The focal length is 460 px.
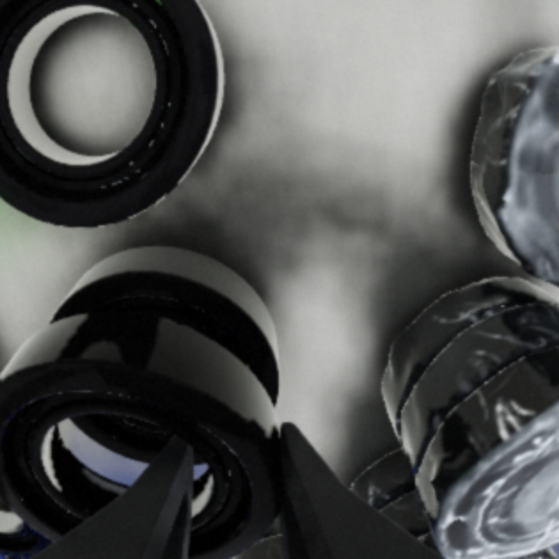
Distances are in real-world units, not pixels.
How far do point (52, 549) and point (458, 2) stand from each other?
15.6 cm

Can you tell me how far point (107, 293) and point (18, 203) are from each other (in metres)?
0.03

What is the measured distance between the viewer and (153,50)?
0.317 ft

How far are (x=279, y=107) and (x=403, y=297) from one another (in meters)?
0.07

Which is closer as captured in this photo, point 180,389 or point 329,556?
point 329,556

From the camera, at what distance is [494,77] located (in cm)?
11.4

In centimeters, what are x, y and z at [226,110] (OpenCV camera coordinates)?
(-1.5, -4.6, 12.0)

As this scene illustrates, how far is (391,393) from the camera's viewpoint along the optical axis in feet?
0.48

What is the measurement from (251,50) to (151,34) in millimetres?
30

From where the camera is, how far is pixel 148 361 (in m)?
0.08

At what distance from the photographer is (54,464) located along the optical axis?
10.0 cm

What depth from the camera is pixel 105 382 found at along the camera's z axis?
0.259 feet

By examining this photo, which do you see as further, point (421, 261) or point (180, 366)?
point (421, 261)

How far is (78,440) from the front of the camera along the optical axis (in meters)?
0.17

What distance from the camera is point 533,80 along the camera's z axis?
10.0 centimetres

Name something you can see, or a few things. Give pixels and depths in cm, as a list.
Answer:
- black ring [137,378]: 7.9 cm

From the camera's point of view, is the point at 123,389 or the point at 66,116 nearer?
the point at 123,389

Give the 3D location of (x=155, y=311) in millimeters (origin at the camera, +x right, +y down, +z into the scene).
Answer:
(-34, 9, 125)
